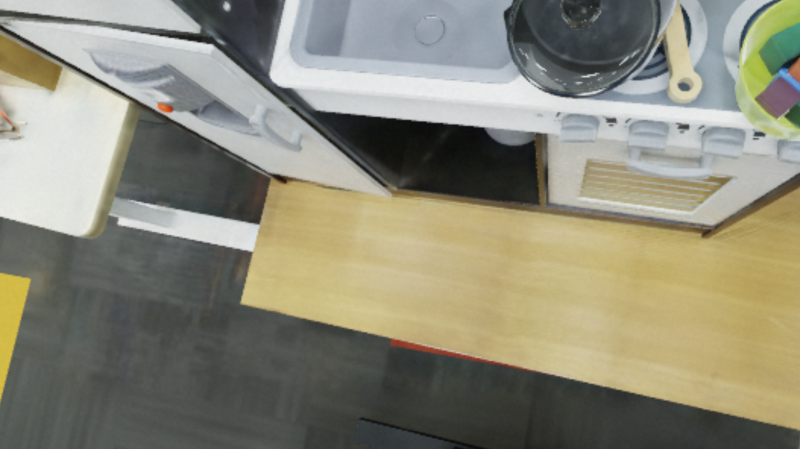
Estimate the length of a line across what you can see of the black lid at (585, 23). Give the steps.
True size ≈ 12.0 cm
Opposite edges: (507, 23), (660, 23)
Size in the image = 660 − 507 = 153 px
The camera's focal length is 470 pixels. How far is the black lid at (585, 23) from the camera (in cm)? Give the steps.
Depth = focal length × true size ÷ size in the image = 470 × 12.0 ÷ 153 = 36.9 cm
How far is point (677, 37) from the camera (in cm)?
42.7
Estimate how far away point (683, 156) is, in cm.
55.8
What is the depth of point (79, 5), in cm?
42.6
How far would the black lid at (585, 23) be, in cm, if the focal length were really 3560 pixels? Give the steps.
Depth = focal length × true size ÷ size in the image = 3560 × 12.0 ÷ 153 = 279.2 cm
